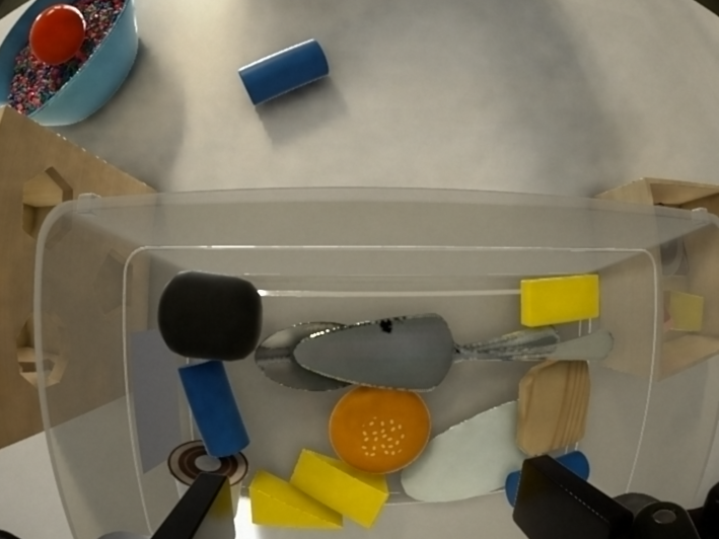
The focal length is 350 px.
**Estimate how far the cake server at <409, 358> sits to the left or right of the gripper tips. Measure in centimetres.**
right: 3.2 centimetres

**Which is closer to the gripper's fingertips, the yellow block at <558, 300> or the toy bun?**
the toy bun

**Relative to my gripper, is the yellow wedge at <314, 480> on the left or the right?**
left

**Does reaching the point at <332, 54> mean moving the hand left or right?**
left

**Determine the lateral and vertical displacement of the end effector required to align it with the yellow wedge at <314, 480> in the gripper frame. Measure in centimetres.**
left: 2.2 centimetres / down: 6.6 centimetres

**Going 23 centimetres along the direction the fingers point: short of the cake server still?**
no

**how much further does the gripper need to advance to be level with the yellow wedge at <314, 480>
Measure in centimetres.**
11.8 centimetres

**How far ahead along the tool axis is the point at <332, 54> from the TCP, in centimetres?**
13.2 centimetres

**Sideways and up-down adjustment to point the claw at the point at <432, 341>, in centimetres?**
right: 4.6 centimetres / up: 2.7 centimetres

